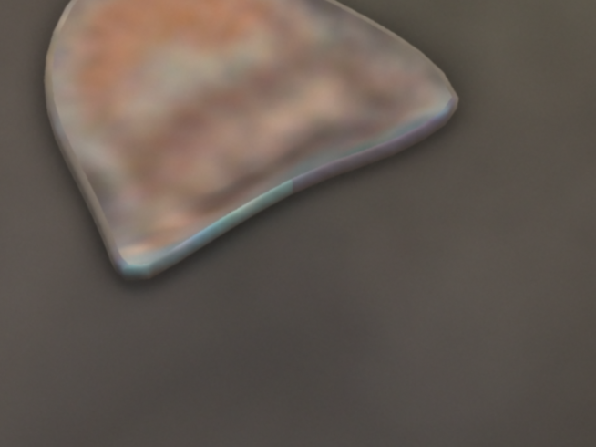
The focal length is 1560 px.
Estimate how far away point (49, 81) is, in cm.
26.7
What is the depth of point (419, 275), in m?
0.242
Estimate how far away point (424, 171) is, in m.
0.255
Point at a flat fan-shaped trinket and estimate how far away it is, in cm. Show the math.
Location: (179, 129)
Endpoints: (63, 155), (350, 9)
Span in pixels = sqrt((350 - 63)**2 + (155 - 9)**2) = 322 px
Real span ~ 5.8 cm
Distance = focal length * real span / span in pixels = 1560 * 5.8 / 322 = 28.1 cm
